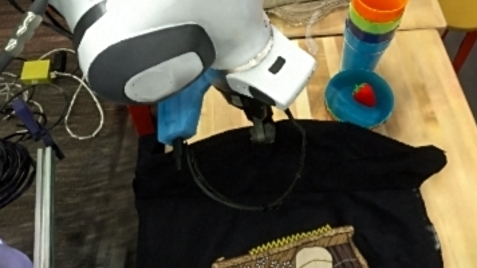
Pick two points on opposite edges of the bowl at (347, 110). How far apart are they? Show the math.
Real size ≈ 12.2 cm
Opposite edges: (325, 97), (393, 97)
Size in pixels = 393 − 325 = 68 px
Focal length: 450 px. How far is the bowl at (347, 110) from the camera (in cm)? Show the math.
Depth = focal length × real size / size in pixels = 450 × 12.2 / 68 = 80.7 cm
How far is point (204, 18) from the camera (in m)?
0.38
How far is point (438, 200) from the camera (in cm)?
75.8
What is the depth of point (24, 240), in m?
1.66
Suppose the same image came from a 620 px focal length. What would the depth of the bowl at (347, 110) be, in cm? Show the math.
Depth = focal length × real size / size in pixels = 620 × 12.2 / 68 = 111.2 cm
